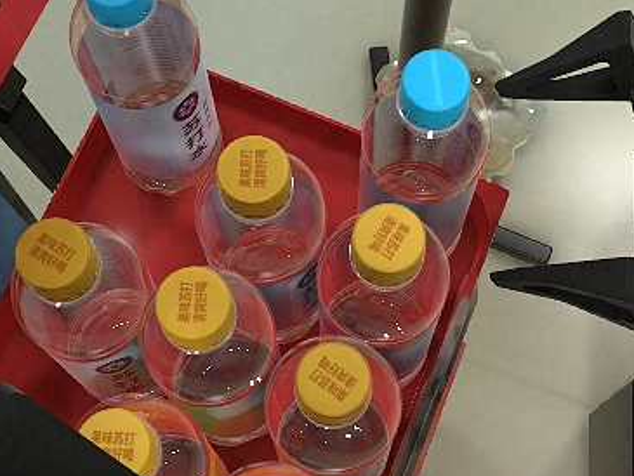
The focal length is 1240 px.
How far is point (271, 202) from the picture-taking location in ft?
1.66

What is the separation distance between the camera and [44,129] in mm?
774

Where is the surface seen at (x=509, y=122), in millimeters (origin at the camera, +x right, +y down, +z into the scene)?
(223, -134, 1429)

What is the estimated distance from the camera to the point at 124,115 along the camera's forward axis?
60.3 cm

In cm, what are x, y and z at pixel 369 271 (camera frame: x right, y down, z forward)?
(2.1, 1.4, 49.9)

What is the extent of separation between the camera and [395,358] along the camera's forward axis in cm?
58.7

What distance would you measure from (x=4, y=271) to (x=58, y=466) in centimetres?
47.6

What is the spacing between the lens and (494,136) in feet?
4.66

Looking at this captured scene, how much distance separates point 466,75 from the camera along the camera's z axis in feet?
1.69

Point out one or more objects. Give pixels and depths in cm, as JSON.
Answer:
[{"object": "blue capped bottle", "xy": [145, 94], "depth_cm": 57.8}]

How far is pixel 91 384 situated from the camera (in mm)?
617

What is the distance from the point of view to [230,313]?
1.611 ft
